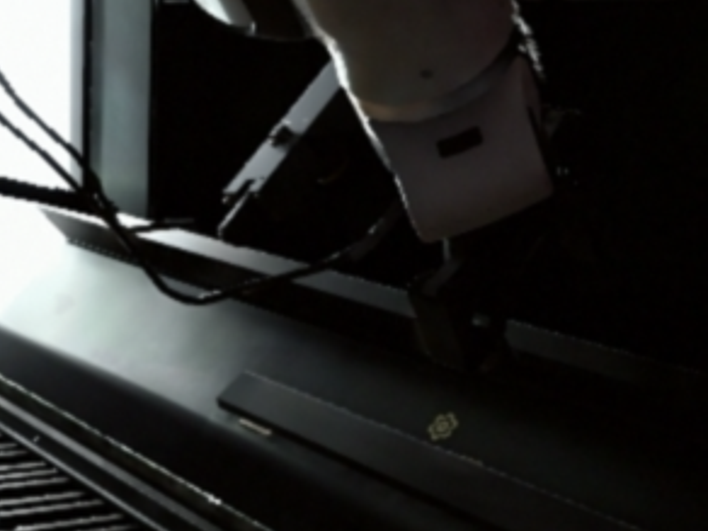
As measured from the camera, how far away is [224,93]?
1.266 metres

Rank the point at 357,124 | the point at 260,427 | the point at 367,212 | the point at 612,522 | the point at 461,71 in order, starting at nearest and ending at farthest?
the point at 461,71 → the point at 357,124 → the point at 612,522 → the point at 260,427 → the point at 367,212

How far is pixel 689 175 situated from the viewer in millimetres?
811

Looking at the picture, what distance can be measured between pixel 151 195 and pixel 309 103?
0.716m

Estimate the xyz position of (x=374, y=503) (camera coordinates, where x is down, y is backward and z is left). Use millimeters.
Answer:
(160, -877, -14)

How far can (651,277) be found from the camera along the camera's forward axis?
0.841 metres

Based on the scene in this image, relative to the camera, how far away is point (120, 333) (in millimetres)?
1237

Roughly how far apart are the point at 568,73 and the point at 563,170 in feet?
0.529

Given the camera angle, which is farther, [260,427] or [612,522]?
[260,427]

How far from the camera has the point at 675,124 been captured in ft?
2.686

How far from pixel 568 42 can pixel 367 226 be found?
268mm

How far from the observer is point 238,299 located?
115.9cm

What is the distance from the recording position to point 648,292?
843 mm

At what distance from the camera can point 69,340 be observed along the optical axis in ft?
4.212

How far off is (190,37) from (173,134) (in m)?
0.103

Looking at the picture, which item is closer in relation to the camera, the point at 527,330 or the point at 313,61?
the point at 527,330

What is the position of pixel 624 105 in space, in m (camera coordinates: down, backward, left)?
(-0.105, -0.853, -0.177)

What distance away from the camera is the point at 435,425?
0.897m

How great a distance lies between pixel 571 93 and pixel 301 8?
14.12 inches

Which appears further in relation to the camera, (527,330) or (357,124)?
(527,330)

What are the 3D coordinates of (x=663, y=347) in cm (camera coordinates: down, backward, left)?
(5.3, -83.5, -19.9)

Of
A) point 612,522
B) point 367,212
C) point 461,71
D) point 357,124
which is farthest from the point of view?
point 367,212

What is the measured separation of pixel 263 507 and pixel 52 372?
15.48 inches
